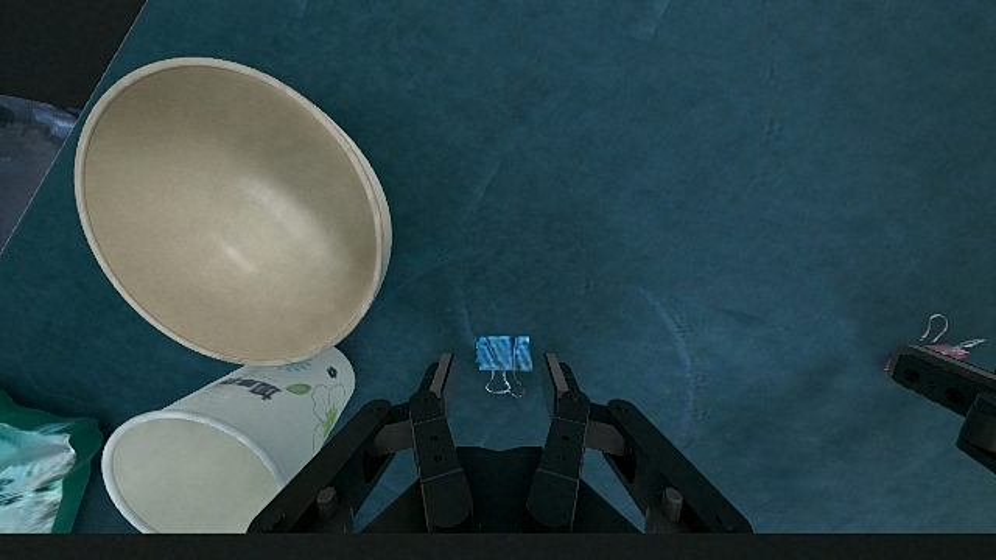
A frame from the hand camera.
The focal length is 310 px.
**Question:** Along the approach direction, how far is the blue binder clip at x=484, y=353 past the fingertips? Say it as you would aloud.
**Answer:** Eleven millimetres.

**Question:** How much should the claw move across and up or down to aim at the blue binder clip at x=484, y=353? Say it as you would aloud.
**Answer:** Left: eight millimetres, up: five millimetres.

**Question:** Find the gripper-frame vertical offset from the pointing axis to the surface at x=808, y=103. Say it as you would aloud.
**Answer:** Up: one hundred forty millimetres.

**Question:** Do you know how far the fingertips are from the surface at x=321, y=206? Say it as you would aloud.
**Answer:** One hundred thirty-two millimetres.

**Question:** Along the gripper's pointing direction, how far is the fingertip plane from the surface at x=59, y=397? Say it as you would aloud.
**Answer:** Twenty-four millimetres.

